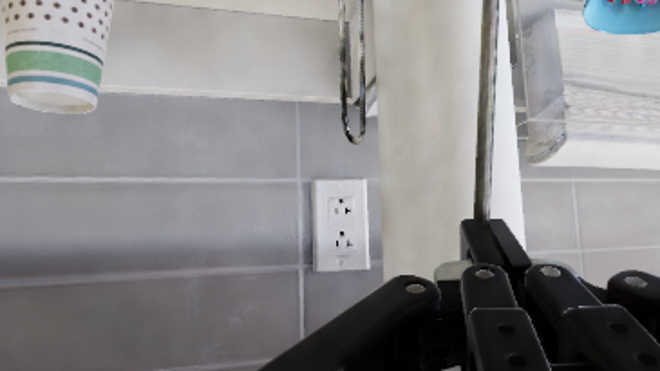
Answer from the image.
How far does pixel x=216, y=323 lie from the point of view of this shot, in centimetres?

55.1 centimetres.

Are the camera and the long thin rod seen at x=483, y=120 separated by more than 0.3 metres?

No.

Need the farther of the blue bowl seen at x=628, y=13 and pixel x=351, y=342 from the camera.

The blue bowl seen at x=628, y=13.

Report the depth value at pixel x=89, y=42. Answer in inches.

15.9 inches.

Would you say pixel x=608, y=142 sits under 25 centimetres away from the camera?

No.

